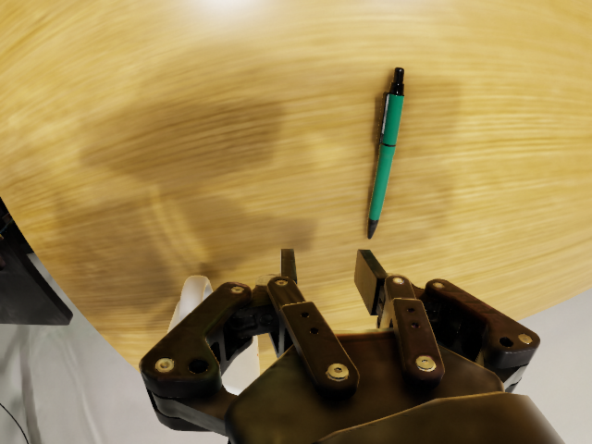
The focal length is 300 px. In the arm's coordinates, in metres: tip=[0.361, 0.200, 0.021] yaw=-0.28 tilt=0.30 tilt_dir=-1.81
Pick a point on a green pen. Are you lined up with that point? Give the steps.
Green pen: pixel (386, 129)
Going straight down, the gripper lands at: (310, 198)
Error right in the picture: about 0.046 m
Error up in the picture: about 0.062 m
Picture right, in the arm's axes = (cos(yaw), sin(yaw)) = (cos(-0.28), sin(-0.28)) = (0.961, -0.276)
Picture up, in the arm's axes = (-sin(yaw), cos(yaw)) = (0.276, 0.961)
Move = error right * picture right + error up * picture up = 0.046 * (0.961, -0.276) + 0.062 * (0.276, 0.961) = (0.061, 0.047) m
Target = tip + move = (0.361, 0.200) + (0.061, 0.047) = (0.422, 0.247) m
Length of the move = sqrt(0.061^2 + 0.047^2) = 0.077 m
Lined up (within 0.02 m)? 0.077 >= 0.02, so no
